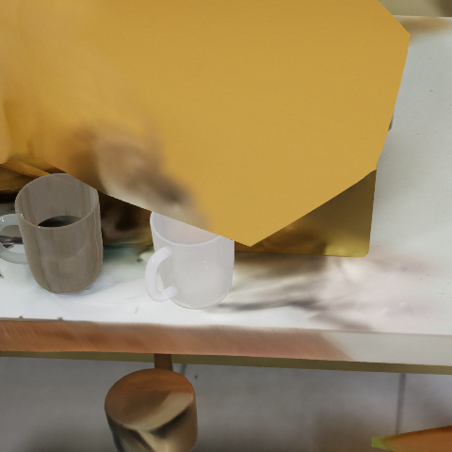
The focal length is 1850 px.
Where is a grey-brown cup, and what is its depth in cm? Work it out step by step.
Location: (54, 256)
Edges: (51, 174), (51, 292)
Apparent size = 292 − 174 = 118 px
True size ≈ 10.7 cm
Distance = focal length × true size ÷ apparent size = 1850 × 10.7 ÷ 118 = 167.8 cm
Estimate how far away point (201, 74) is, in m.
1.611
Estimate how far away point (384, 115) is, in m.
1.625
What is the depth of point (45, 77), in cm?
161.8
